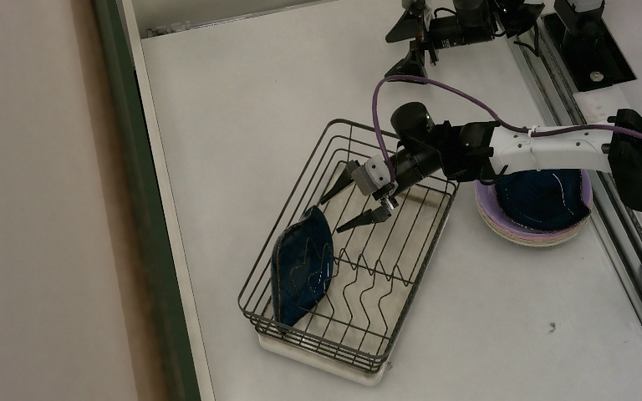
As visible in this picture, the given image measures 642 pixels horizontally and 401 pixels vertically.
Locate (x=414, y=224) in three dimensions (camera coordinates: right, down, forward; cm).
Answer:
(15.7, 4.0, 190.5)

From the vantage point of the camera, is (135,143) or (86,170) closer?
(86,170)

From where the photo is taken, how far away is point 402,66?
2.034m

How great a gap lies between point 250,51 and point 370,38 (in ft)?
0.783

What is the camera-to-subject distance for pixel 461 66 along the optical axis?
218.5 cm

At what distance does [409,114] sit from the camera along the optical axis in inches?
66.04

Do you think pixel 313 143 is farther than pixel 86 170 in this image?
Yes

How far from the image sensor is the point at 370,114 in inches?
83.49

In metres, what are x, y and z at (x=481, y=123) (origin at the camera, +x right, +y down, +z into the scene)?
(0.240, -0.116, 1.690)

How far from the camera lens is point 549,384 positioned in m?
1.790

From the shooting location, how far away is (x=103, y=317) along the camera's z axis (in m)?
1.074

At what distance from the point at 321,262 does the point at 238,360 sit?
209 millimetres

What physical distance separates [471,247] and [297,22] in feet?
2.043

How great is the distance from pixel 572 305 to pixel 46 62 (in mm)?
1089

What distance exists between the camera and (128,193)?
2.077m

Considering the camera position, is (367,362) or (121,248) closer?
(121,248)

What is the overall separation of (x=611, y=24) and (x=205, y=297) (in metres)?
0.980

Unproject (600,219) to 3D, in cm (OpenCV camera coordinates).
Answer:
(49.1, 3.3, 198.4)

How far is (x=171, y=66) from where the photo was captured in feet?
7.236

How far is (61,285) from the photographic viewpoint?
2.675 feet

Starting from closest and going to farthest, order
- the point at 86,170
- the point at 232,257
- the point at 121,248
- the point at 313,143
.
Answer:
the point at 86,170
the point at 121,248
the point at 232,257
the point at 313,143

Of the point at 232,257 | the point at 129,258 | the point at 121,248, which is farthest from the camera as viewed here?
the point at 232,257

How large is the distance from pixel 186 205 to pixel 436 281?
1.524ft
